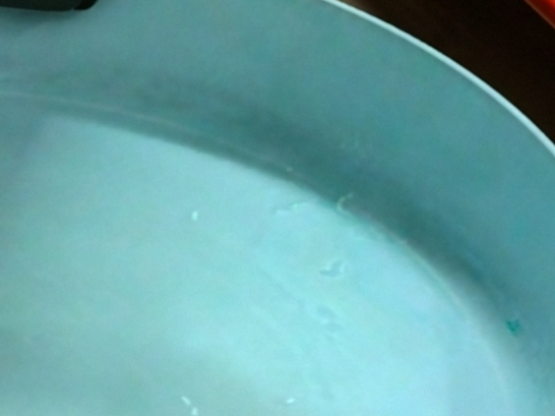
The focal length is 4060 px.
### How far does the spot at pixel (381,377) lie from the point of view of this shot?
approximately 54.4 centimetres

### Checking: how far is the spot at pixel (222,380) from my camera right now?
approximately 54.2 centimetres

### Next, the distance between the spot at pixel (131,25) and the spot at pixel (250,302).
approximately 5.8 centimetres

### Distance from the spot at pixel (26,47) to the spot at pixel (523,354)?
approximately 9.6 centimetres

